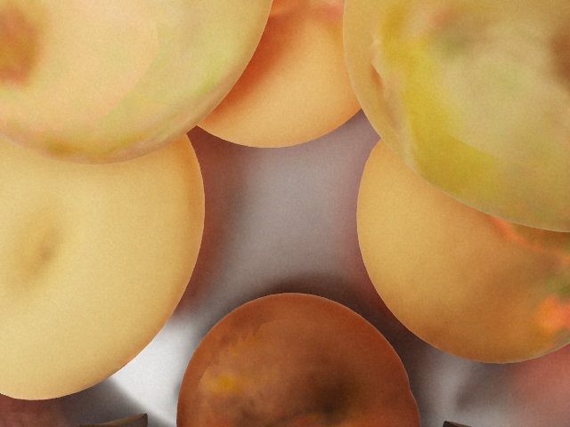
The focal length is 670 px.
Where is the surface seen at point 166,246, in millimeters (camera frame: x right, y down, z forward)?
(-32, 9, 181)

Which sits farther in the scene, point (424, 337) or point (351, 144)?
point (351, 144)

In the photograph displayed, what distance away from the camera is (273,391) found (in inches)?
7.42

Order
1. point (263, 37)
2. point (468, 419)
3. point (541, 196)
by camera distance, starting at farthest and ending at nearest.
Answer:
point (468, 419) → point (263, 37) → point (541, 196)

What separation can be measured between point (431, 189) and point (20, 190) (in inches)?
4.15

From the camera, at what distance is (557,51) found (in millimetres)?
122

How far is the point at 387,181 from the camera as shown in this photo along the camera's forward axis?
18.5 cm

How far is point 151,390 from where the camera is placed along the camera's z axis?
0.750 ft

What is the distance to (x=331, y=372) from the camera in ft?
0.62

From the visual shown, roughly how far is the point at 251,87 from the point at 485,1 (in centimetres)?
6.7

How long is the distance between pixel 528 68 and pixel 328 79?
6.3 cm

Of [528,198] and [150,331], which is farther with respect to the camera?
[150,331]

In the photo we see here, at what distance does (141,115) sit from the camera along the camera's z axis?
135 millimetres

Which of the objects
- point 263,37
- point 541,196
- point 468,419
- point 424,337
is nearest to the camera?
point 541,196

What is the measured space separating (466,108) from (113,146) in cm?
7.2

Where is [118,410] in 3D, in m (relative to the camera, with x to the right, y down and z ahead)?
(-0.056, 0.067, 0.228)

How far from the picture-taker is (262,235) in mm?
229

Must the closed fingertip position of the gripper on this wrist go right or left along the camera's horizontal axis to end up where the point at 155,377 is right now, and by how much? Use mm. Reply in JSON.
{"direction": "left", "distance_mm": 47}

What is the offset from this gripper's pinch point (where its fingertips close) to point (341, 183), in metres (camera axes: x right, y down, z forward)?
(0.016, -0.078, 0.007)

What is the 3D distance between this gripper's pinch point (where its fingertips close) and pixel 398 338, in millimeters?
44

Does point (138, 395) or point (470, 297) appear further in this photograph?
point (138, 395)

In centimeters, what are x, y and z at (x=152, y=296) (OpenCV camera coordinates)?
(-3.6, 2.2, 18.2)

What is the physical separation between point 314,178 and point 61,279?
0.306 ft

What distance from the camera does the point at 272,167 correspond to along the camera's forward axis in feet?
0.75

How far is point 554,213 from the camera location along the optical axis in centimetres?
13.4

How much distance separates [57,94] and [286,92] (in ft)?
0.21
